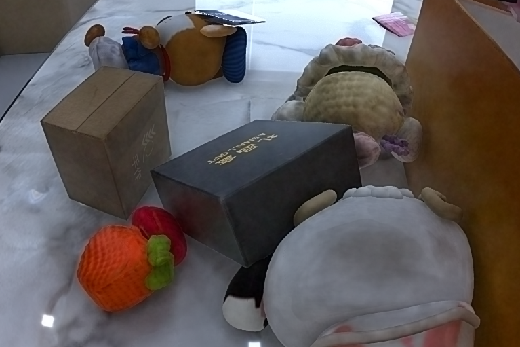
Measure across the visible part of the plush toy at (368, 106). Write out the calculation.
Real size ≈ 7.9 cm
Edge pixels: (303, 70), (422, 136)
Size in pixels = √((422 − 303)² + (136 − 70)²) = 136 px
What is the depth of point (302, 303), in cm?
12.2
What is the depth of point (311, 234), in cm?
13.3
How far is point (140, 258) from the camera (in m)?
0.15
